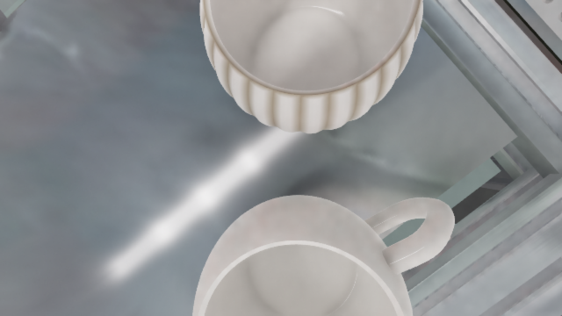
Of the point at (258, 280) and the point at (210, 43), which one is farther from the camera?
the point at (258, 280)
distance from camera to the point at (543, 15)?
15.1 centimetres
What's the camera's distance to the point at (345, 312)?
15.3 centimetres
Give me the range from the camera to the point at (335, 226).
9.9 centimetres
What distance is there between the point at (210, 43) and the point at (253, 67)?
6.7 centimetres
How far from the point at (543, 15) is the point at (258, 280)?
24.8 centimetres
Let me check the distance from the point at (335, 226) to the point at (308, 247).
6.9 centimetres
